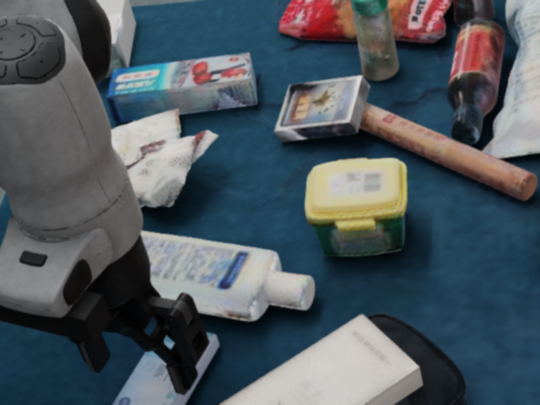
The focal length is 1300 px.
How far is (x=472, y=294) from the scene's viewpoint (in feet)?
3.706

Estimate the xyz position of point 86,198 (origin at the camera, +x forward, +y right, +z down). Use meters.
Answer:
(0.904, -0.128, -0.003)

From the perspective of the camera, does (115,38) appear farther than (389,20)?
Yes

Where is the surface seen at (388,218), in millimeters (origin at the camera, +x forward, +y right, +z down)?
(1145, 104, 14)

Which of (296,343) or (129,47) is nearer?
(296,343)

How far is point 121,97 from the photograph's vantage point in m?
1.393

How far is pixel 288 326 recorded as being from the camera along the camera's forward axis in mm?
1144

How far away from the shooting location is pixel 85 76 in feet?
2.866

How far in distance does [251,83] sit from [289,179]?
137 millimetres

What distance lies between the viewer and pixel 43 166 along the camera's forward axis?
87.3 centimetres

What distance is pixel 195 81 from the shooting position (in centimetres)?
138.3

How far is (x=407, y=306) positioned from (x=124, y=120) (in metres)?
0.433

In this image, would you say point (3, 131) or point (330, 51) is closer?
point (3, 131)

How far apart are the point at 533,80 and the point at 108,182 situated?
1.678 ft

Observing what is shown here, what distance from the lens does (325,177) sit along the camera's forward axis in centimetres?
118.8

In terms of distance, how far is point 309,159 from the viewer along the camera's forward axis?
1309 millimetres

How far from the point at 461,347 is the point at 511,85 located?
0.336 meters

